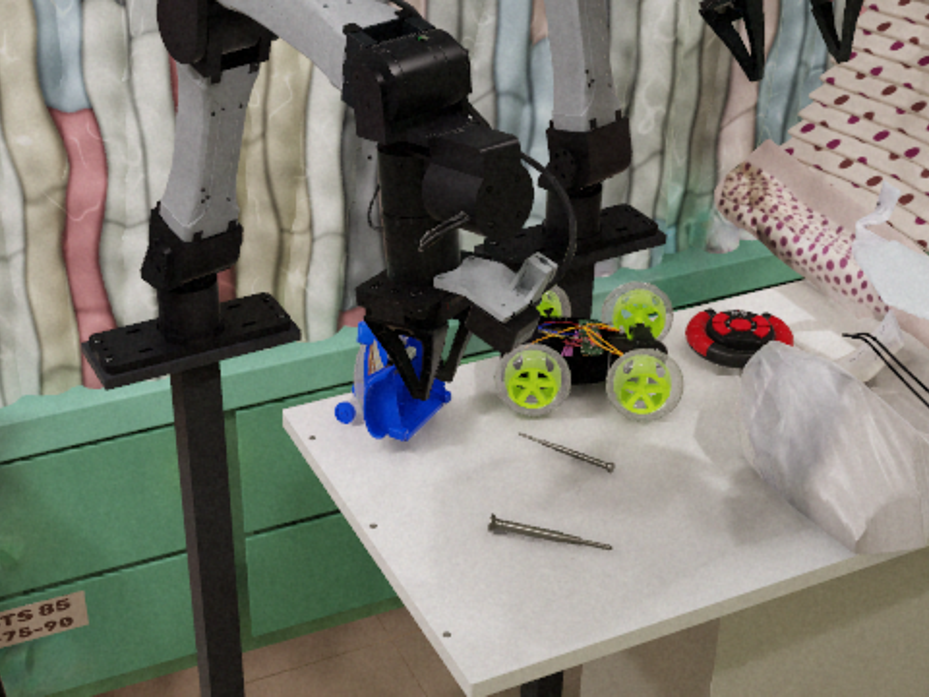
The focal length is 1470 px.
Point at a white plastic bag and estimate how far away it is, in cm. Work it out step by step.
Position in the image: (825, 446)
Edges: (791, 505), (882, 399)
Span in pixels = √((882 - 791)² + (505 - 399)²) = 140 px
True span ≈ 11.7 cm
Distance = focal length × true span / span in pixels = 1470 × 11.7 / 140 = 122.8 cm
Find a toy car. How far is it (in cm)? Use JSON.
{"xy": [583, 357], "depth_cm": 138.0}
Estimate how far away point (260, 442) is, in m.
2.28
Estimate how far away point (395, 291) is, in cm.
110.4
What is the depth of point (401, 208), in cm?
108.6
